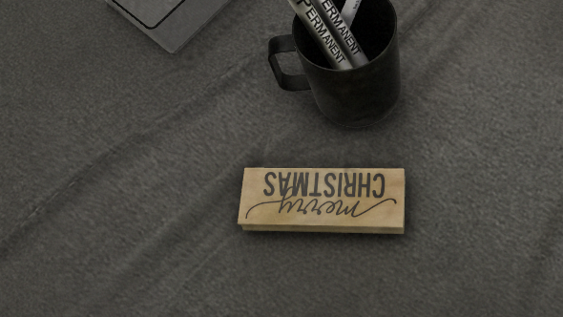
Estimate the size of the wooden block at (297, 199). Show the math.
Real size ≈ 13.6 cm
Edges: (240, 198), (404, 201)
Size in pixels = √((404 − 240)² + (201 − 198)²) = 164 px
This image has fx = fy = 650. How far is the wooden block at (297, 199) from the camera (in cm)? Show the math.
Depth = focal length × real size / size in pixels = 650 × 13.6 / 164 = 53.9 cm
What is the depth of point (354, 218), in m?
0.52
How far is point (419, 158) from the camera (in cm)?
55.8
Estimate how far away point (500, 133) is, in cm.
55.6
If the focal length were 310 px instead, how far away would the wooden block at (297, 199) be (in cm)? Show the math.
Depth = focal length × real size / size in pixels = 310 × 13.6 / 164 = 25.7 cm
